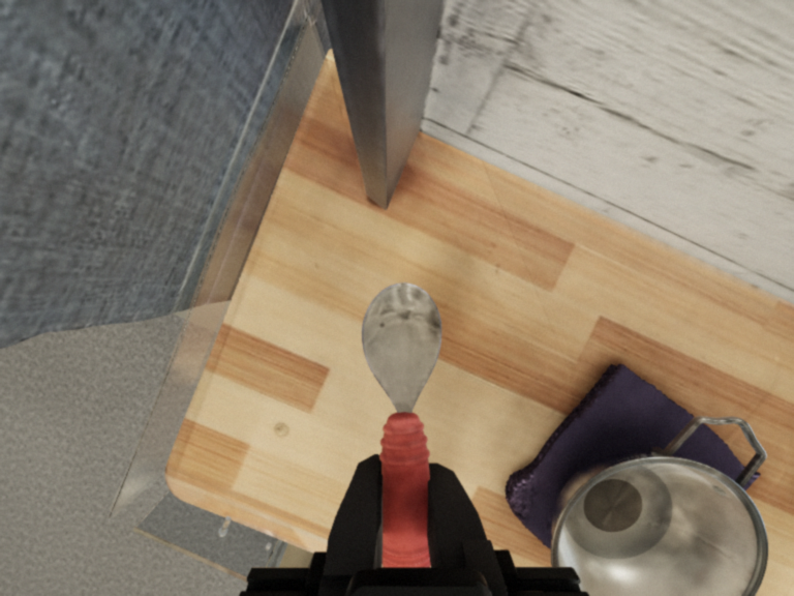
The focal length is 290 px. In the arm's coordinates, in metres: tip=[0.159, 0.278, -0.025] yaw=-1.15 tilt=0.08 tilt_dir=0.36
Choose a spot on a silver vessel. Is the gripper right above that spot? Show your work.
Silver vessel: at (602, 507)
Spot straight below the gripper: (403, 431)
Gap right in the picture ≈ 0.113 m
Gap up in the picture ≈ -0.041 m
Picture right, in the arm's axes = (cos(yaw), sin(yaw)) = (cos(-1.15), sin(-1.15)) = (0.408, -0.913)
Picture up, in the arm's axes = (-sin(yaw), cos(yaw)) = (0.913, 0.408)
Move = gap right * picture right + gap up * picture up = 0.113 * (0.408, -0.913) + (-0.041) * (0.913, 0.408) = (0.009, -0.120) m
Target = tip + move = (0.159, 0.278) + (0.009, -0.120) = (0.168, 0.158) m
Distance to move = sqrt(0.009^2 + (-0.120)^2) = 0.120 m
Lined up (within 0.02 m)? 0.120 >= 0.02, so no
